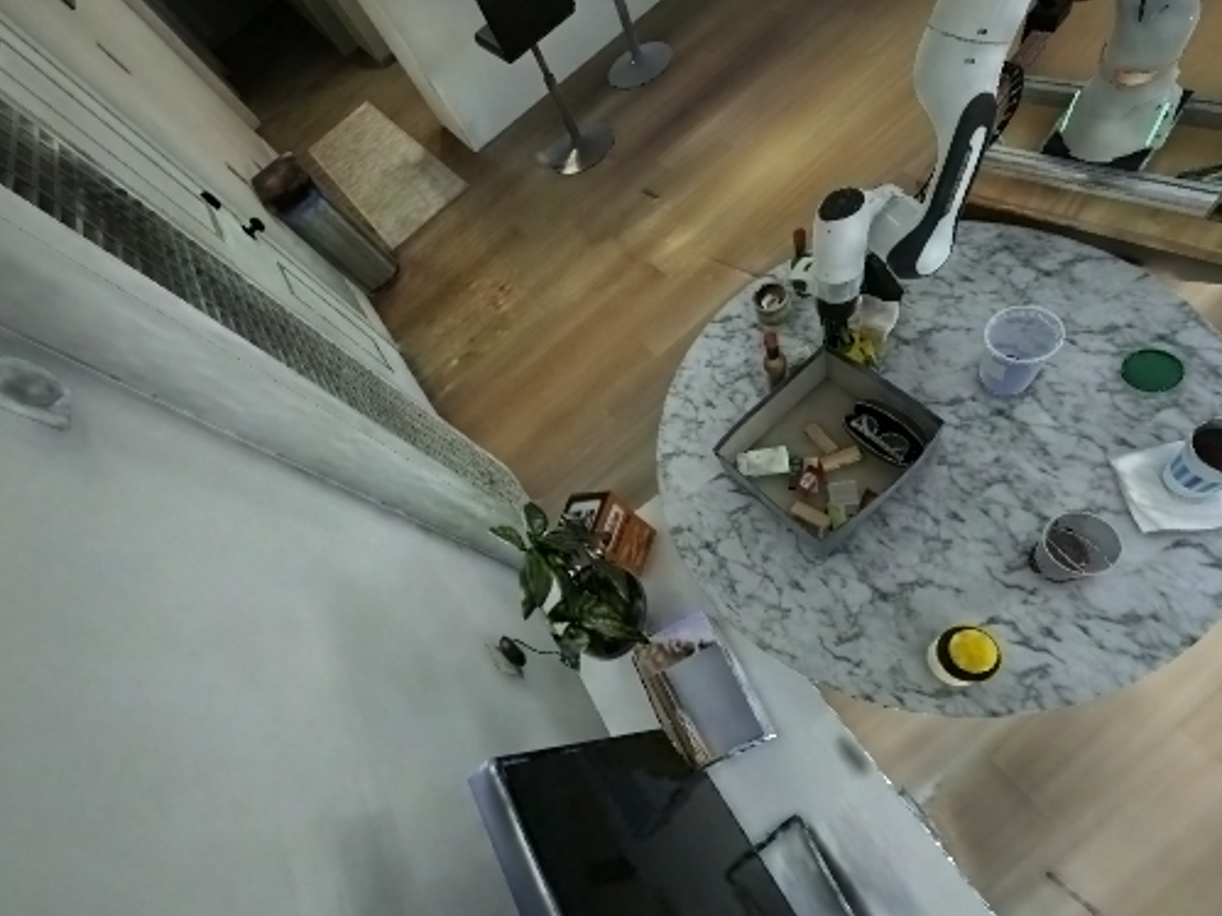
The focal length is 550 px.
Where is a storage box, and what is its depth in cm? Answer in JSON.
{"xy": [833, 383], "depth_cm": 115.6}
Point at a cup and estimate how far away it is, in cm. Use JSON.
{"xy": [1220, 459], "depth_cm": 85.5}
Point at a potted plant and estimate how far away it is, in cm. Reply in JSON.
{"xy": [606, 628], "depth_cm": 88.0}
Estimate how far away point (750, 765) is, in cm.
104.1
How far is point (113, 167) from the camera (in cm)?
145.8
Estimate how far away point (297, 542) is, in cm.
96.8
